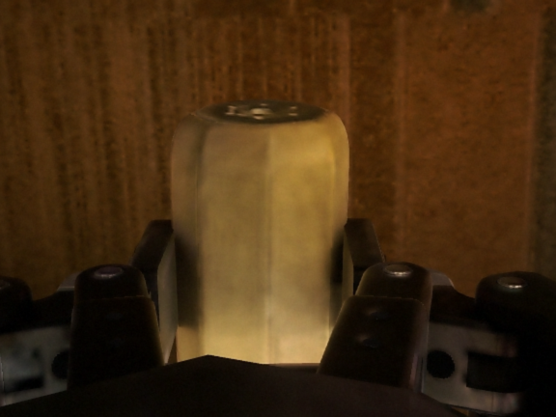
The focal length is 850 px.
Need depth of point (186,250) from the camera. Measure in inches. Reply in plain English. Looking through the camera, point (186,250) is about 6.9 in away.
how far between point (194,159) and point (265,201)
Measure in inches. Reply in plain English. The distance from point (194,159) to point (265,201) is 0.7 in.
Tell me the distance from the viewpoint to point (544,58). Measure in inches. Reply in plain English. The distance from the camera to point (544,58) is 38.5 in.
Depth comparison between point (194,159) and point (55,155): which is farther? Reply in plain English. Between point (194,159) and point (55,155), the object deeper in the scene is point (55,155).
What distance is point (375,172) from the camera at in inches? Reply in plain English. By my estimate, point (375,172) is 40.4 in from the camera.
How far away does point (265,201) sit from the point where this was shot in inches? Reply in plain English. From where the picture was taken, point (265,201) is about 6.4 in away.
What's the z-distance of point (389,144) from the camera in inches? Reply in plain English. The camera is separated from point (389,144) by 40.0 in.
